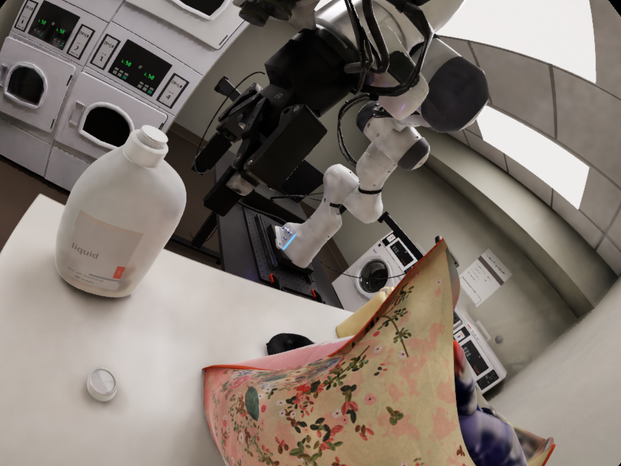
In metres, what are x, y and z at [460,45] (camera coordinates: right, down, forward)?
(1.021, -1.283, 1.289)

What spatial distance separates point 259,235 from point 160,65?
1.124m

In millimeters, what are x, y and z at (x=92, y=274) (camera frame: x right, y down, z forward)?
(-330, 61, 303)

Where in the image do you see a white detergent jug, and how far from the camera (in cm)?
(109,228), 27.6 cm

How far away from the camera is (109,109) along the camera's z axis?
1101 millimetres

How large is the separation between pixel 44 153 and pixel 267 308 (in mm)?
1802

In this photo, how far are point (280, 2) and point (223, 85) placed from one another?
0.794 meters

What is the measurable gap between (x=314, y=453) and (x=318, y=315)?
67.5 centimetres

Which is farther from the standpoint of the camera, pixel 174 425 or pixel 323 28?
pixel 174 425

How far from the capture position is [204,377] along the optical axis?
0.390 m

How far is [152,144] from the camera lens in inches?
10.40

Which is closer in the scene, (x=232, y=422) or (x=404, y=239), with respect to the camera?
(x=232, y=422)

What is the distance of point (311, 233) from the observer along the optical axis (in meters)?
0.957

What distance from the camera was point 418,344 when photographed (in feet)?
0.703

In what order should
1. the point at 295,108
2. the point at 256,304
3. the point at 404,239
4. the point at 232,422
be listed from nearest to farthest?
the point at 295,108, the point at 232,422, the point at 256,304, the point at 404,239

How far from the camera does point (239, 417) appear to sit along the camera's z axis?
0.228 metres

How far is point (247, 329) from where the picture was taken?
562 millimetres

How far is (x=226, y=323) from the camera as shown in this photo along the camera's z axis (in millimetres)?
531
